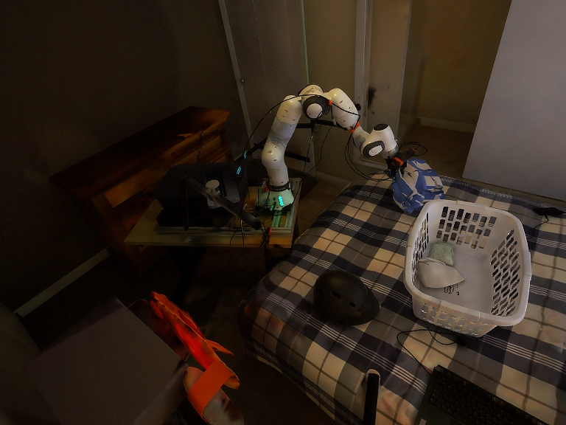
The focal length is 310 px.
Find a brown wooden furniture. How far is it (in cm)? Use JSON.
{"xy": [136, 184], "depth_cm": 232.2}
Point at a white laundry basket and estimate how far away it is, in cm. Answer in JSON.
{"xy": [462, 298], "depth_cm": 138.1}
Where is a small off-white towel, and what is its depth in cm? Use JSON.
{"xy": [442, 275], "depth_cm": 142.2}
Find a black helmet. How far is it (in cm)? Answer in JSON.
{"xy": [340, 289], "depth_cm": 129.4}
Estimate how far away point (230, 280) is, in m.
2.438
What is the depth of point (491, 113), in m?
2.070
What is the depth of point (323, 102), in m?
1.358
